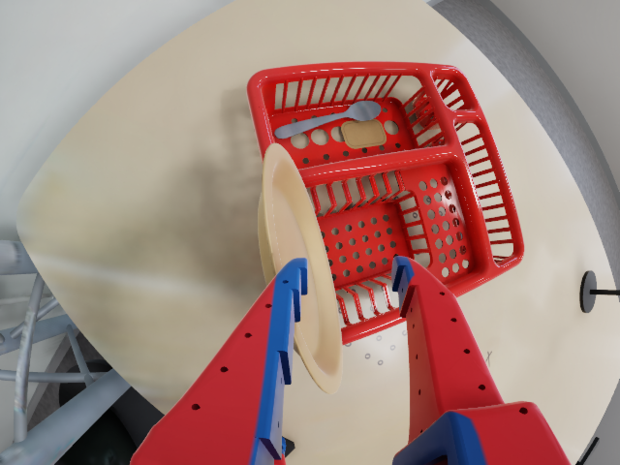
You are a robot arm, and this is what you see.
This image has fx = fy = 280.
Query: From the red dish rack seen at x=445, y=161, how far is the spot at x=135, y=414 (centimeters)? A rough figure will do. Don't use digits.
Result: seventy-three centimetres
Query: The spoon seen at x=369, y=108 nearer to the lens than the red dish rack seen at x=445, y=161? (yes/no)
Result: no
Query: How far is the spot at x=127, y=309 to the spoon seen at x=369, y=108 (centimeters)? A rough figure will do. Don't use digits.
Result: thirty-eight centimetres
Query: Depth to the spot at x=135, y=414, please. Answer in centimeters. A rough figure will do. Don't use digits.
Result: forty-two centimetres
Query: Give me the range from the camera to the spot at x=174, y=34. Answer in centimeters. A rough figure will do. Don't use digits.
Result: thirty-six centimetres
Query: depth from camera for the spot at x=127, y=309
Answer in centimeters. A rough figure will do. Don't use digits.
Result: twenty-six centimetres
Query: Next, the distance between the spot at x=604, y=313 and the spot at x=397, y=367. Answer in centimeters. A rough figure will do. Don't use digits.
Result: seventy-two centimetres
